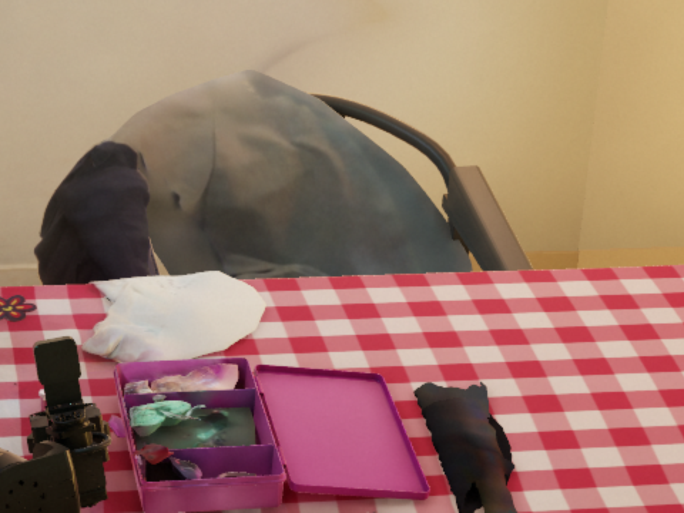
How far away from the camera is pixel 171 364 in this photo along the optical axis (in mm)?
2833

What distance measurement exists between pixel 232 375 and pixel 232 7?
1703 millimetres

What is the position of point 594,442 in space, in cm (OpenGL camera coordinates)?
(31.8, -23.4, -280.7)

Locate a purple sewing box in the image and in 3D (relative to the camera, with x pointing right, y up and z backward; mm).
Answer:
(356, 438), at (19, -225, -2761)

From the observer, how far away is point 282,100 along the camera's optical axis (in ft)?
12.17

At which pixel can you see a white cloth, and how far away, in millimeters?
(188,322), 2962 millimeters

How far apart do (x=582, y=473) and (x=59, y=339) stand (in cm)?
70.8

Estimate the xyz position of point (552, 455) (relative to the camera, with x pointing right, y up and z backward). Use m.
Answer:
(0.262, -0.247, -2.774)

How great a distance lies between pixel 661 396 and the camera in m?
2.92

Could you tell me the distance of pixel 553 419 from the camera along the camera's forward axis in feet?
9.35

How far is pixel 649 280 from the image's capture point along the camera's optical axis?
321.6 centimetres

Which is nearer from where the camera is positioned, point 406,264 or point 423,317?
point 423,317

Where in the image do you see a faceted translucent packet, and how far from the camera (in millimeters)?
(193,470), 2618 millimeters

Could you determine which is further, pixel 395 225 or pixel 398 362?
pixel 395 225

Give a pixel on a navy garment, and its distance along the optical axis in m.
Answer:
[79, 211], 3.459 m

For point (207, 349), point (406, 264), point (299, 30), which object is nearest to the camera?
point (207, 349)

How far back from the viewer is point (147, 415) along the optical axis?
2.71 metres

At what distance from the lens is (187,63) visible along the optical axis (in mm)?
4431

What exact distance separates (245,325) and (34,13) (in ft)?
4.95

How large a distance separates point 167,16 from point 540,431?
5.915 ft

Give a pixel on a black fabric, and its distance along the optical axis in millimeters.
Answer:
(453,415), 2814 millimeters

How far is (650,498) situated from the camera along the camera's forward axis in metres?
2.70
